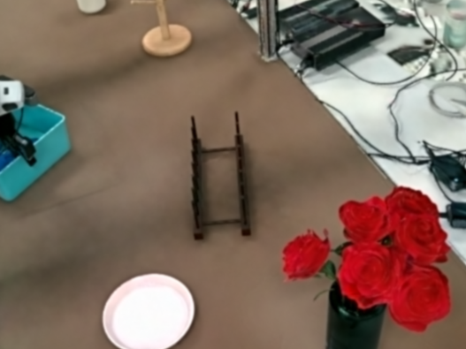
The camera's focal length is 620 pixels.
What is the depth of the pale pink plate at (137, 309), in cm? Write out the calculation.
Actual size ≈ 18.3 cm
Edge pixels: (107, 335), (190, 293)
Apparent size = √((190 − 107)² + (335 − 293)²) = 93 px
Depth = focal length × actual size / apparent size = 620 × 18.3 / 93 = 122.0 cm
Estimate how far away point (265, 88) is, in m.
1.697
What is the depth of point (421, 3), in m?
1.886
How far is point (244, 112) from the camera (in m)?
1.643
